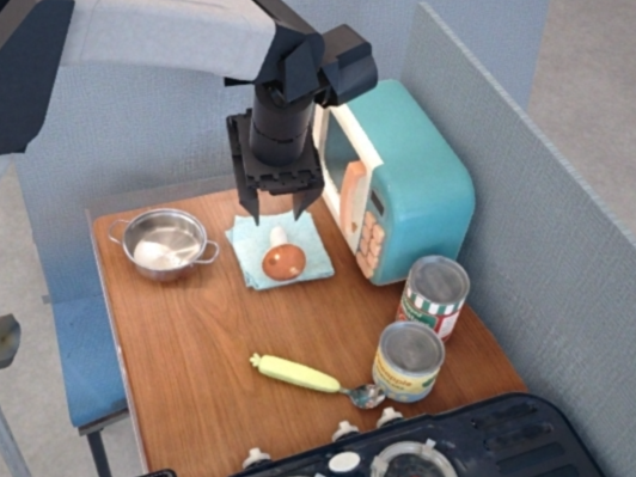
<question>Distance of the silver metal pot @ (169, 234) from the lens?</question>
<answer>The scene depth at the silver metal pot @ (169, 234) is 35.3 in.</answer>
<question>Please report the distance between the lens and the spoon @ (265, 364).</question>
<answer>The scene depth at the spoon @ (265, 364) is 30.5 in.</answer>
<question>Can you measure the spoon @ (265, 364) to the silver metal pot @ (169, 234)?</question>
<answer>Measured point to point, the spoon @ (265, 364) and the silver metal pot @ (169, 234) are 8.9 in apart.</answer>
